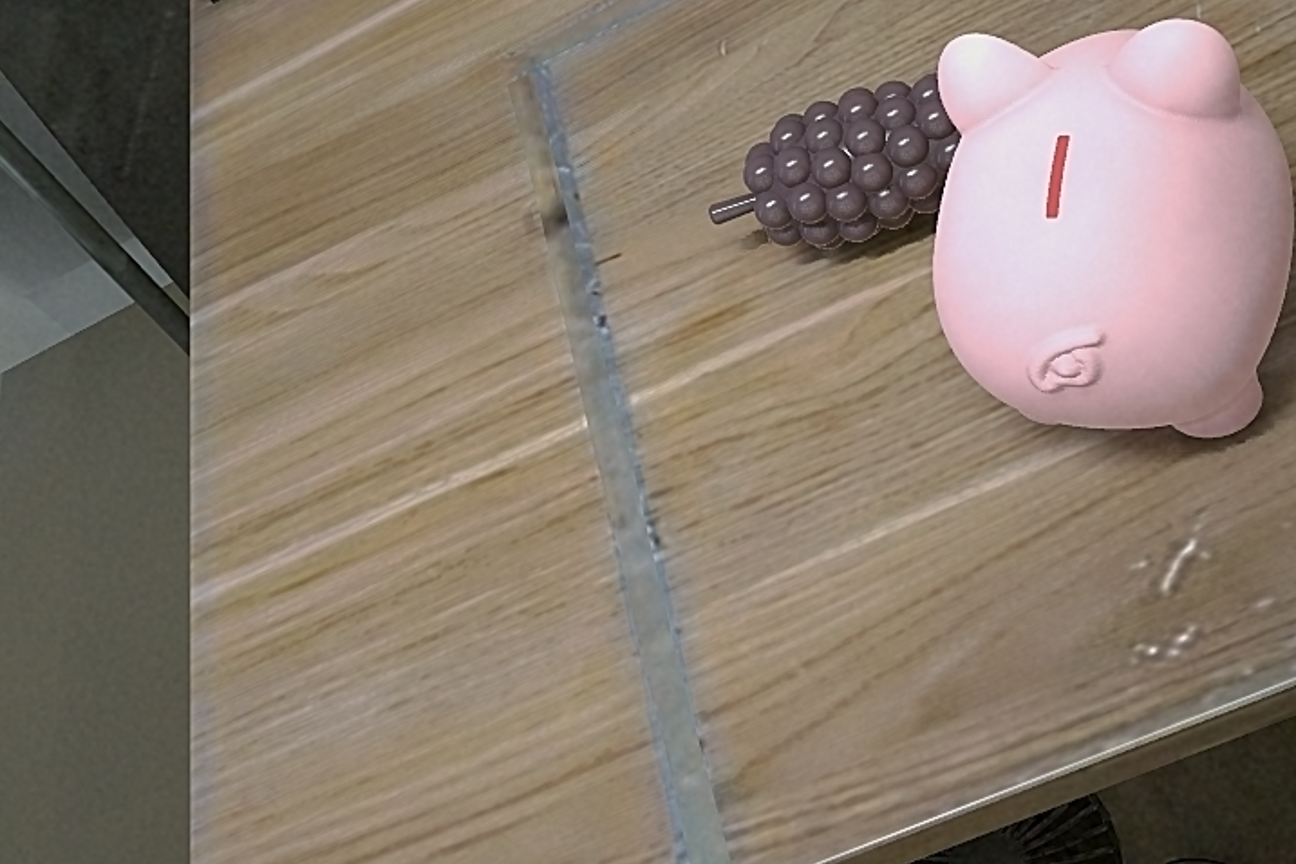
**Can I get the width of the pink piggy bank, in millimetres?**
117 millimetres

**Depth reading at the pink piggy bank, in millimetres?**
539 millimetres

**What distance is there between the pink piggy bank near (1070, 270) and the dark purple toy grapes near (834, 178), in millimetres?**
154 millimetres

